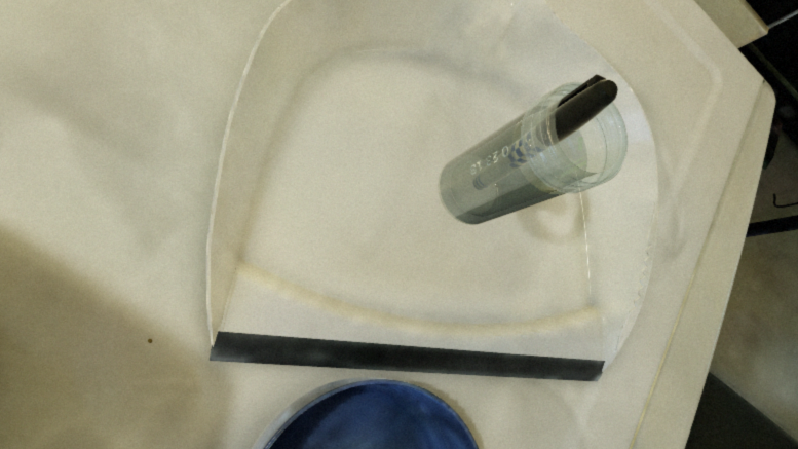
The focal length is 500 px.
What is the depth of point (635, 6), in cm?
39.6
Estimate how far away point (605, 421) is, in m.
0.310
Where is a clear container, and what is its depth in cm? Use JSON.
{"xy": [470, 190], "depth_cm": 25.6}
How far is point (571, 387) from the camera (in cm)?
30.6
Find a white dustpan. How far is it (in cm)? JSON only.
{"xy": [571, 275], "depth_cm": 31.8}
